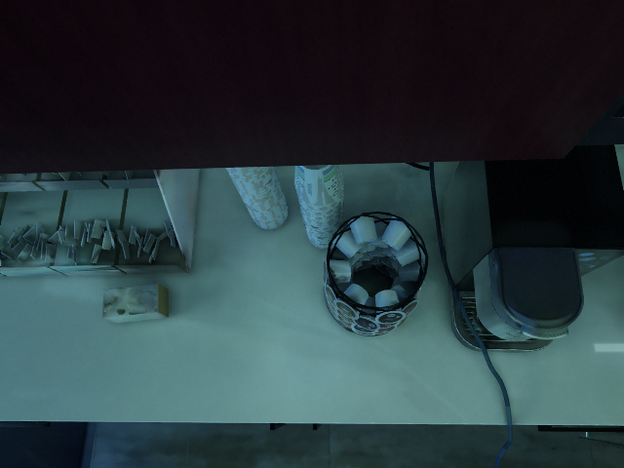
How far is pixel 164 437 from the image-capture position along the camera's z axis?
1760 mm

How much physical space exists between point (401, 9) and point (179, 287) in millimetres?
889

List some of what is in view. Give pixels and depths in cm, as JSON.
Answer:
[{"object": "coffee pod carousel", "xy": [370, 277], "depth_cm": 101.0}, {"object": "blue cable", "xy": [509, 428], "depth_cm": 90.7}]

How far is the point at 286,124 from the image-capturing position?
0.386 meters

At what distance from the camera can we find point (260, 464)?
5.600 ft

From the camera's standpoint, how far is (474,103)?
35.8 cm

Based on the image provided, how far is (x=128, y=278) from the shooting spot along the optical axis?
1.066 m

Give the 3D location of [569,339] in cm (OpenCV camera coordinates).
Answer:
(52.4, 21.5, 95.8)

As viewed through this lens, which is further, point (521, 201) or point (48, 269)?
point (48, 269)

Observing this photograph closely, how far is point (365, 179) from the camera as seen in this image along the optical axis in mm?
1105

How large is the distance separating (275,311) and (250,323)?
6.0 centimetres

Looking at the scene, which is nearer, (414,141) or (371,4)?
(371,4)

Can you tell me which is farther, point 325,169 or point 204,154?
point 325,169

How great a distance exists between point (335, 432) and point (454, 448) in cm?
42.6

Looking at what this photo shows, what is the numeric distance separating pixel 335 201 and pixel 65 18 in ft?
1.899

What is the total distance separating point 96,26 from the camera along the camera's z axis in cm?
28.5

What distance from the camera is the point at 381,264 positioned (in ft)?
3.110

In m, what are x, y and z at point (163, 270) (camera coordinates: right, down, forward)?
(-0.325, 0.080, 1.029)
